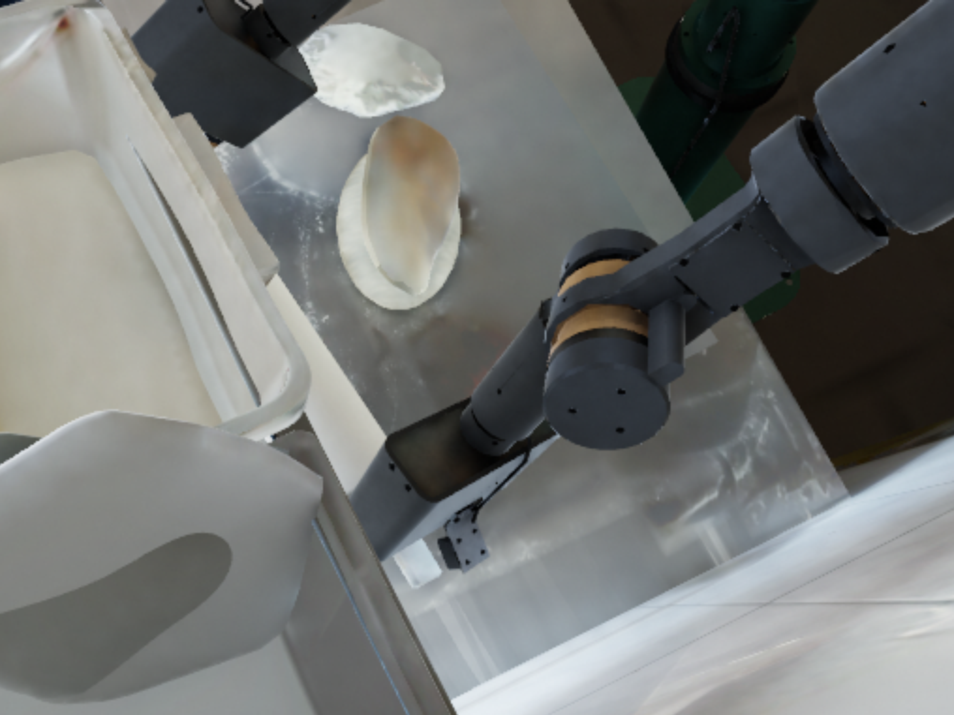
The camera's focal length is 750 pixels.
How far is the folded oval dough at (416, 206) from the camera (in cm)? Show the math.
Real size ≈ 8.3 cm
Opposite edges: (360, 197), (454, 213)
Size in pixels = √((454 − 360)² + (213 − 197)²) = 95 px
Depth = focal length × real size / size in pixels = 750 × 8.3 / 95 = 65.5 cm
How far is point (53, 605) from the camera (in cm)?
25.5
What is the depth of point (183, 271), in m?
0.334
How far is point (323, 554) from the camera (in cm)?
29.2
